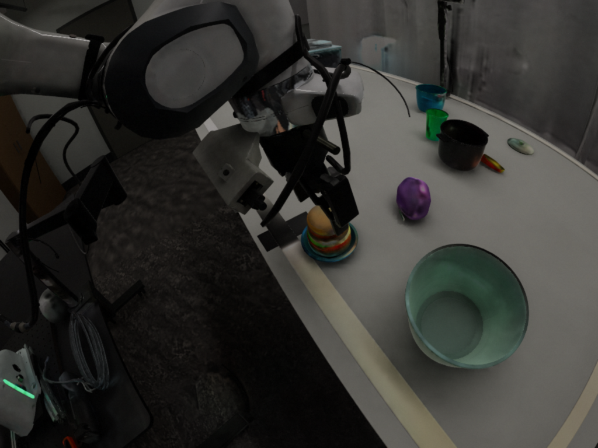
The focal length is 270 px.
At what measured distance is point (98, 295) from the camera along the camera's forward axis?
1.692 ft

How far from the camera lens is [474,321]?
0.974 ft

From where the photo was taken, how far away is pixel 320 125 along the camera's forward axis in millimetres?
132

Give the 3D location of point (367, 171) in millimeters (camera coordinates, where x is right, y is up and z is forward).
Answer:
(153, 118, 571)

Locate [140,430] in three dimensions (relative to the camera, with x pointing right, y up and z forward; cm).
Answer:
(-25.9, -33.8, 28.4)

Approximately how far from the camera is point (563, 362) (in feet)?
0.674

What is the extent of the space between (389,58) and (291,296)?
131.9 centimetres

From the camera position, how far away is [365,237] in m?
0.442

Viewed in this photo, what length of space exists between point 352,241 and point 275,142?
0.235 metres

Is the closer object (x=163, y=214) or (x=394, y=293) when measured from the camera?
(x=394, y=293)

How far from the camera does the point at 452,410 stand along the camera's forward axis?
0.227m

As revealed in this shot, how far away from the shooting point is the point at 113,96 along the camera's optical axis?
12.3 centimetres

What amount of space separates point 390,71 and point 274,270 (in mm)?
1276

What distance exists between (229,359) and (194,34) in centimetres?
122.6

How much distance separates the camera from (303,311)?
0.367m

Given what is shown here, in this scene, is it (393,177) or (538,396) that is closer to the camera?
(538,396)

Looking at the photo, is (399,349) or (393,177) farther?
(393,177)
